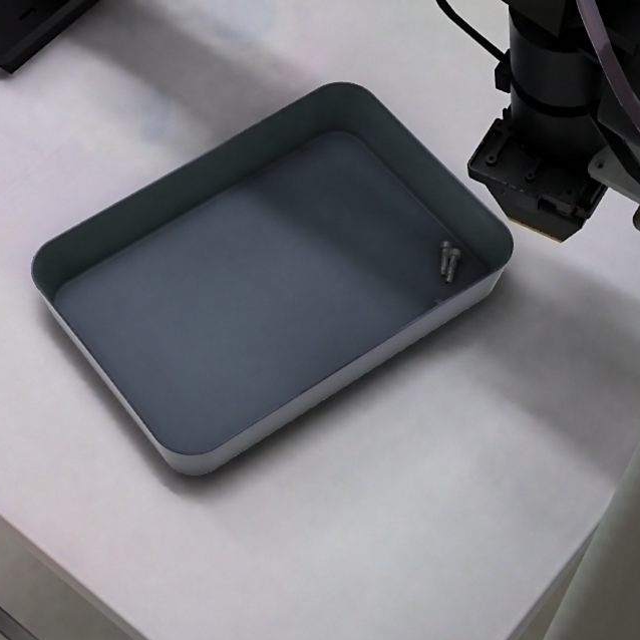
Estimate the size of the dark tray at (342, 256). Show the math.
True span ≈ 26.3 cm
Opposite edges: (100, 375), (438, 159)
Span in the image = √((438 − 100)² + (375 − 159)²) = 401 px
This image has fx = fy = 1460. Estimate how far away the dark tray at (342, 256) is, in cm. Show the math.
Depth = focal length × true span / span in the image = 1460 × 26.3 / 401 = 95.8 cm
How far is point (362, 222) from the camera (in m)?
0.975
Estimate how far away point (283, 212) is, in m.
0.981
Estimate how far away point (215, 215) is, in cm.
98.1
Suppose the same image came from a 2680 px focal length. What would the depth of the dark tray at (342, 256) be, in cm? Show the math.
Depth = focal length × true span / span in the image = 2680 × 26.3 / 401 = 175.8 cm
